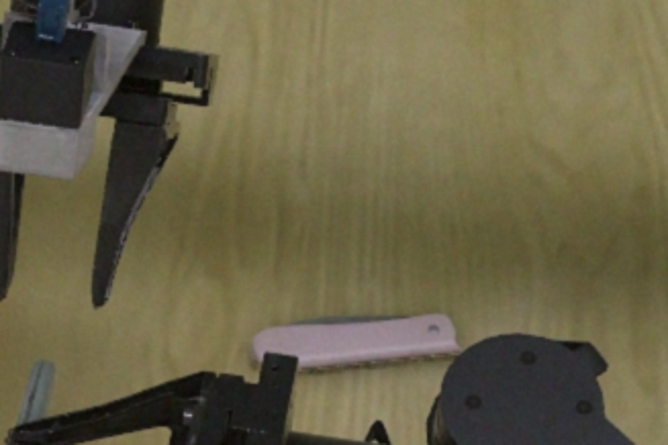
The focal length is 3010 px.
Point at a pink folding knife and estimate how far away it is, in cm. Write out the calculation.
Position in the image: (368, 335)
Edge pixels: (251, 350), (455, 328)
Size in the image = sqrt((455 - 251)**2 + (350 - 328)**2) = 205 px
True size ~ 9.2 cm
Distance = focal length * true size / size in the image = 3010 * 9.2 / 205 = 135.1 cm
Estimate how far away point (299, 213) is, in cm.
137.8
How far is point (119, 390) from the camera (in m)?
1.324
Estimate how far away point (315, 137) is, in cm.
140.0
